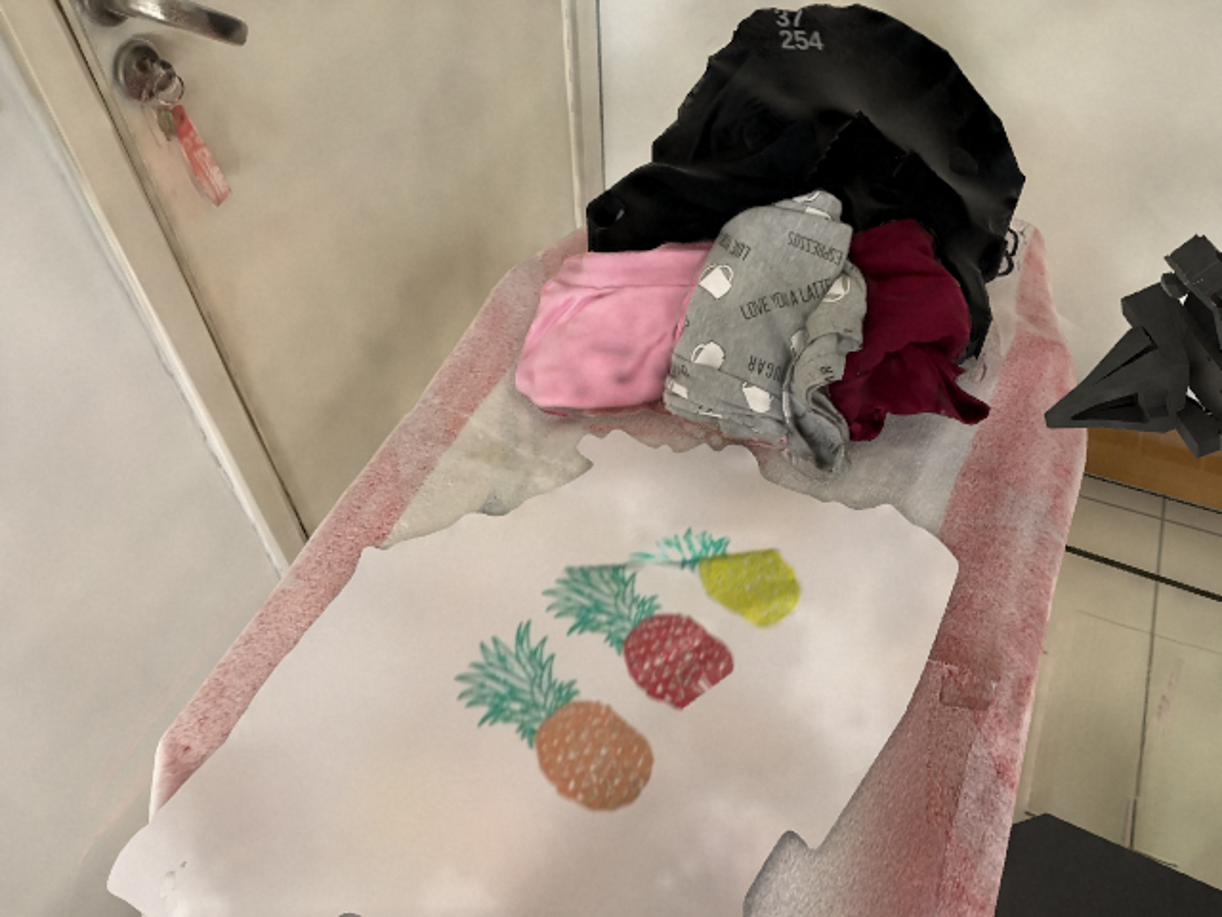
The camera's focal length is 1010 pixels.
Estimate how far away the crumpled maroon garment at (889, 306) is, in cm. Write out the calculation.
True size ≈ 17.4 cm
Opposite edges: (873, 227), (912, 414)
Apparent size = √((912 - 873)² + (414 - 227)²) = 191 px
Distance = focal length · true size / apparent size = 1010 · 17.4 / 191 = 92.0 cm
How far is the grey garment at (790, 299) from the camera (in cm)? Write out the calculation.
True size ≈ 22.7 cm
Opposite edges: (747, 439), (824, 191)
Apparent size = √((824 - 747)² + (439 - 191)²) = 260 px
Distance = focal length · true size / apparent size = 1010 · 22.7 / 260 = 88.2 cm
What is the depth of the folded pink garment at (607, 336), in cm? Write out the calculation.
True size ≈ 16.2 cm
Opposite edges: (590, 416), (627, 250)
Apparent size = √((627 - 590)² + (416 - 250)²) = 170 px
Distance = focal length · true size / apparent size = 1010 · 16.2 / 170 = 96.2 cm
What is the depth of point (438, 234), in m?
1.38
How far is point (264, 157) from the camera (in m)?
1.00
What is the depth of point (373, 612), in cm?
85.6
